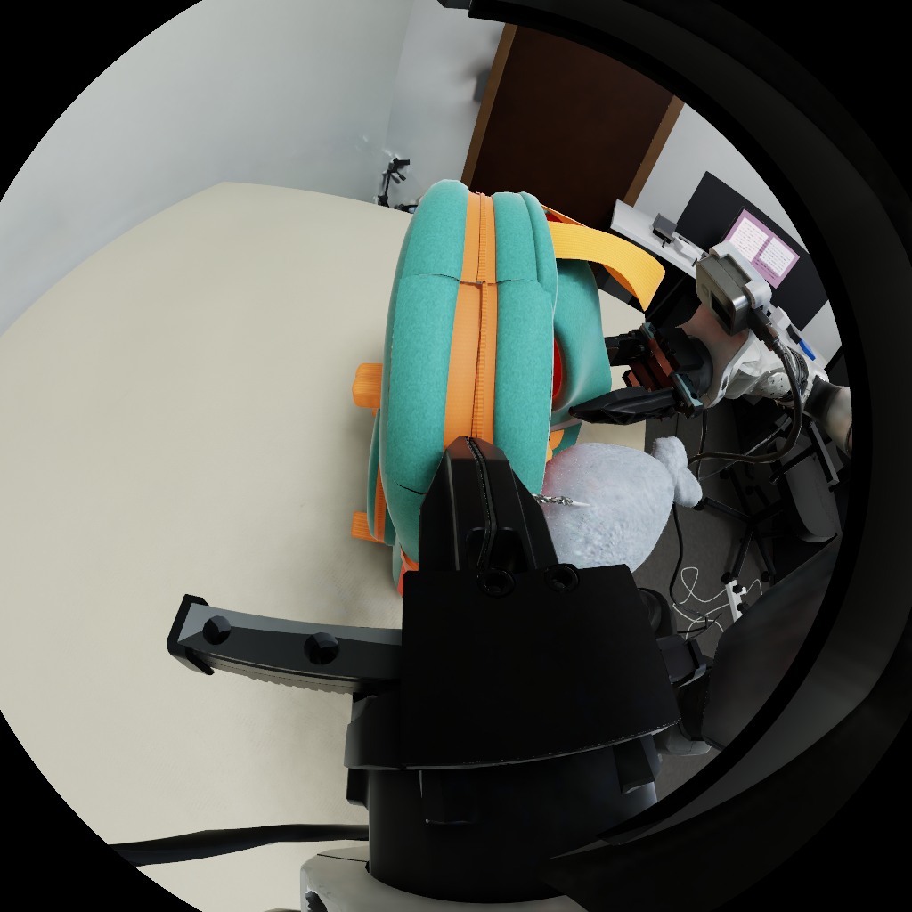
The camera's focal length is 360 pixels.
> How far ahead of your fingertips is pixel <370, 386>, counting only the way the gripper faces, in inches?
About 4.2 in along the axis.
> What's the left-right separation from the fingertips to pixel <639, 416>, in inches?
4.8 in right.
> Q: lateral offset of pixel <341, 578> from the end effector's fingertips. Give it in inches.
Roughly 3.7 in left.
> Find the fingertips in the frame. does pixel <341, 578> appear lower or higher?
Pixel <341, 578> is lower in the frame.
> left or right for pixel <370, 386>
The answer is left.
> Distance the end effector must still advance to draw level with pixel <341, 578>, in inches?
1.8 in along the approach axis.
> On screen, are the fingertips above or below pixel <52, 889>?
The fingertips appear above pixel <52, 889> in the image.
